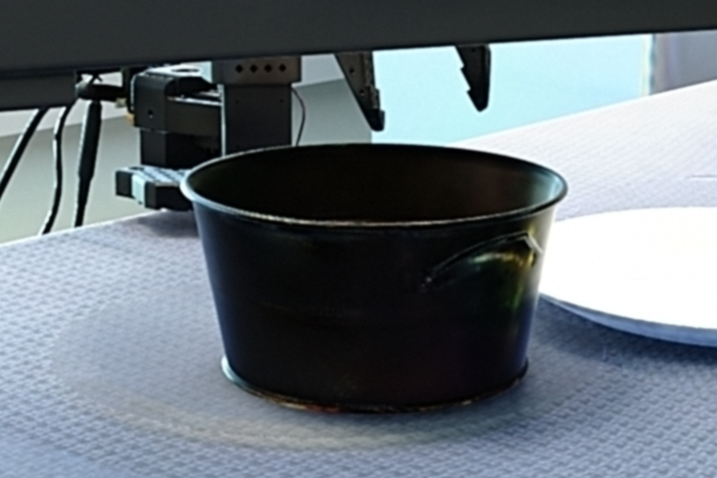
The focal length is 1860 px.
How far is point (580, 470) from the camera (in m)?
0.73
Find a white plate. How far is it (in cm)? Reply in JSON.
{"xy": [605, 282], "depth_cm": 99.6}
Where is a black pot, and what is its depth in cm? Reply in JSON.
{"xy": [366, 279], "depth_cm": 76.2}
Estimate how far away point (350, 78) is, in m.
0.81
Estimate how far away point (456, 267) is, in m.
0.77
